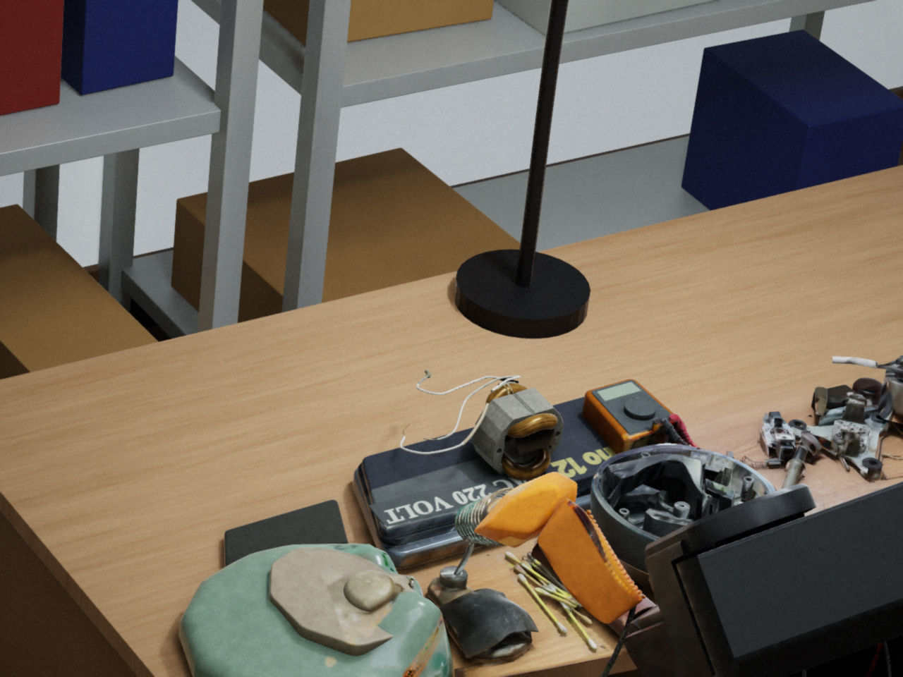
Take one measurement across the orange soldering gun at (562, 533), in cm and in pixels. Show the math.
Real size ≈ 12.0 cm
Opposite edges: (505, 493), (636, 586)
Apparent size = √((636 − 505)² + (586 − 493)²) = 161 px
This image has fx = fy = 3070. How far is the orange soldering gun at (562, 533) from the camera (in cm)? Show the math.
Depth = focal length × real size / apparent size = 3070 × 12.0 / 161 = 228.8 cm
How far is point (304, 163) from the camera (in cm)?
308.4
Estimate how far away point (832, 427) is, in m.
2.60
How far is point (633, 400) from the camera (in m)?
2.50
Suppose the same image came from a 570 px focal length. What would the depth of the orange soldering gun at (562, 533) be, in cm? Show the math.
Depth = focal length × real size / apparent size = 570 × 12.0 / 161 = 42.5 cm
